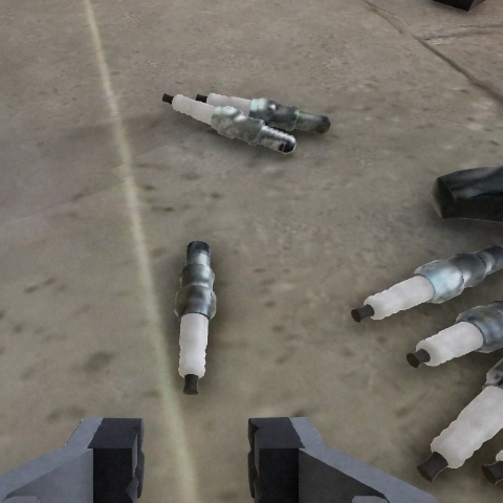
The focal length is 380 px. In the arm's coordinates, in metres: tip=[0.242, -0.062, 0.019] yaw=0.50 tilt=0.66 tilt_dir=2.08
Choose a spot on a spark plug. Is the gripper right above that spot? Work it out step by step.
Spark plug: pixel (197, 303)
Going straight down, the gripper lands at: (197, 466)
Offset right in the picture ≈ 0.000 m
Offset up in the picture ≈ 0.054 m
Picture right, in the arm's axes = (cos(yaw), sin(yaw)) = (cos(0.50), sin(0.50)) = (0.878, 0.479)
Picture up, in the arm's axes = (-sin(yaw), cos(yaw)) = (-0.479, 0.878)
Move = offset right × picture right + offset up × picture up = 0.000 × (0.878, 0.479) + 0.054 × (-0.479, 0.878) = (-0.026, 0.047) m
New position = tip + move = (0.242, -0.062) + (-0.026, 0.047) = (0.216, -0.015) m
Distance to move = √((-0.026)² + 0.047²) = 0.054 m
Lined up (within 0.02 m)? 0.054 ≥ 0.02, so no
